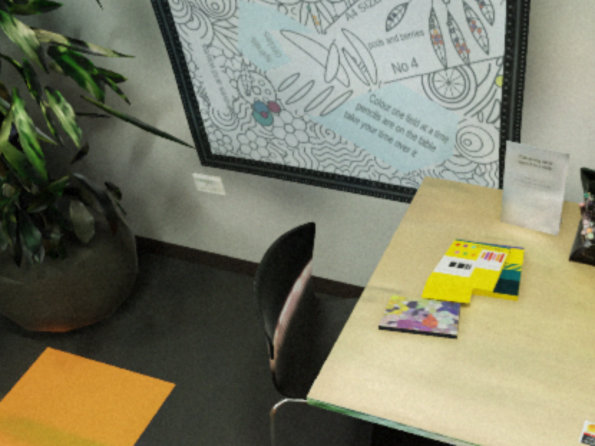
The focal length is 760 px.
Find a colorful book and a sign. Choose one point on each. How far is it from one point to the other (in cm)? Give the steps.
Colorful book: at (439, 324), depth ~ 200.3 cm
Sign: at (534, 198), depth ~ 217.7 cm
Gap across the image ~ 45.2 cm
Depth gap = 217.7 - 200.3 = 17.4 cm
Total distance = sqrt(gap across the image**2 + depth gap**2) = sqrt(45.2**2 + 17.4**2) = 48.4 cm
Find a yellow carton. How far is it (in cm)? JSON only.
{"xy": [459, 276], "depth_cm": 210.7}
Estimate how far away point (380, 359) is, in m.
1.96
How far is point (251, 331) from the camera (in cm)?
306.3
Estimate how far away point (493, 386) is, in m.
1.88
